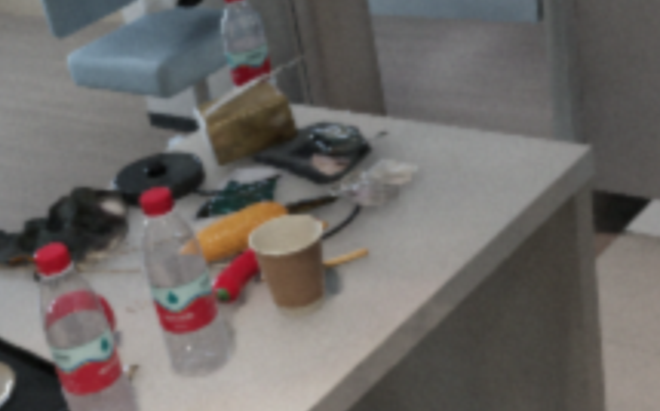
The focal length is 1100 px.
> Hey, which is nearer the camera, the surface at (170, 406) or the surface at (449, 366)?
That would be the surface at (170, 406).
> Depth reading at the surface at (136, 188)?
The depth is 1.51m.
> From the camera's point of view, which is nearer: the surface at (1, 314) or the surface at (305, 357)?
The closer one is the surface at (305, 357).
